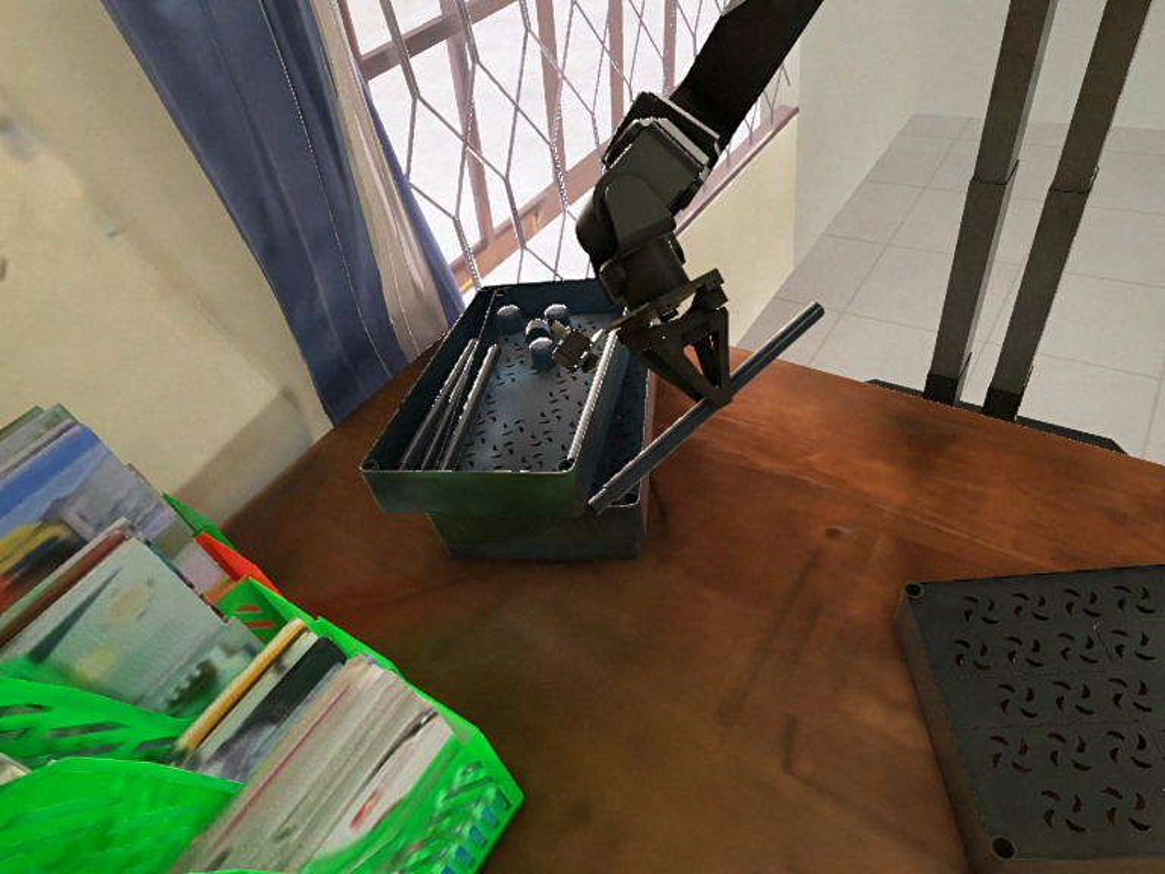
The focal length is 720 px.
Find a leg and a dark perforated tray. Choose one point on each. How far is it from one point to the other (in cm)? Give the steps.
Leg: at (637, 469), depth ≈ 57.4 cm
Dark perforated tray: at (1009, 832), depth ≈ 49.7 cm
Difference across the image ≈ 35.3 cm
Depth difference = 57.4 − 49.7 = 7.7 cm
Straight-line distance = √(difference across the image² + depth difference²) = √(35.3² + 7.7²) = 36.1 cm
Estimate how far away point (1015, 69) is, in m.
0.864
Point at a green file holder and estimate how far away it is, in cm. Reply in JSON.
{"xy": [78, 785], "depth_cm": 38.0}
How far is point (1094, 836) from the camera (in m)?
0.487
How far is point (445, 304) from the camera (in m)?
1.161
